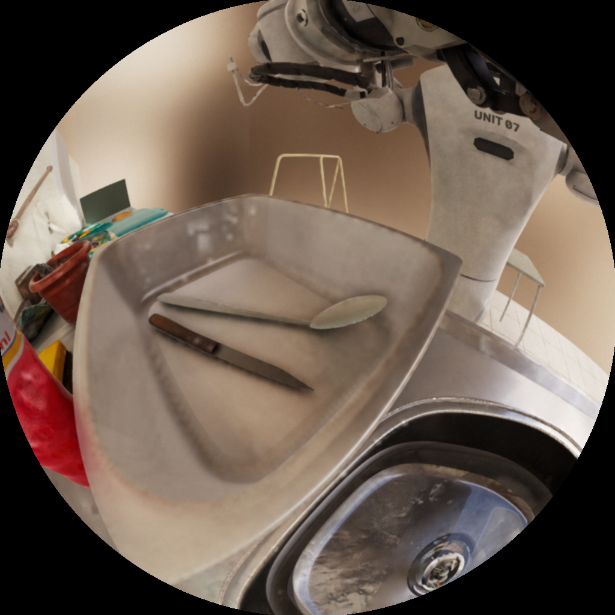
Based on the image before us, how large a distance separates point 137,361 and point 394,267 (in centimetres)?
24.8

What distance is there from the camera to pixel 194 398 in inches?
5.89

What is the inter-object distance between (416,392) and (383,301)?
8.9 centimetres

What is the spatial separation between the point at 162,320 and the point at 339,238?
0.220 m

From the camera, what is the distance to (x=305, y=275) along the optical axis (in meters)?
0.283

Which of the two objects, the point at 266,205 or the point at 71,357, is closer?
the point at 71,357

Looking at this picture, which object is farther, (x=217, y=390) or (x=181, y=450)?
(x=217, y=390)

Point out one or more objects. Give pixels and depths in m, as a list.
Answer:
- metal spoon (338, 315): 0.211 m
- colourful cloth (79, 234): 0.450 m
- table (521, 266): 0.909 m
- knife (229, 352): 0.181 m
- rack (275, 173): 1.103 m

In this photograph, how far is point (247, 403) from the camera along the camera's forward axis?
15.2 cm

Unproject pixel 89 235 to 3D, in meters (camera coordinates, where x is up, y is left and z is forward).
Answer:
(0.285, 0.858, 0.487)

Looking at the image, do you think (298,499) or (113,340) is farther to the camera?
(113,340)

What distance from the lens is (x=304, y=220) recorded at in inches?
9.89

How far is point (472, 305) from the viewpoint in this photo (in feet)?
1.240

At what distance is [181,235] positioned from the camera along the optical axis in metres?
0.253

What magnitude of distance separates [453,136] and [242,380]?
1.436ft

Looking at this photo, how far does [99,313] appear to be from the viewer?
0.104 metres

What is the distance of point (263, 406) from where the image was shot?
15.1cm

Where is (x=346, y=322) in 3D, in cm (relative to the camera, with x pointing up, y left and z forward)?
(-1.4, -3.5, 19.0)
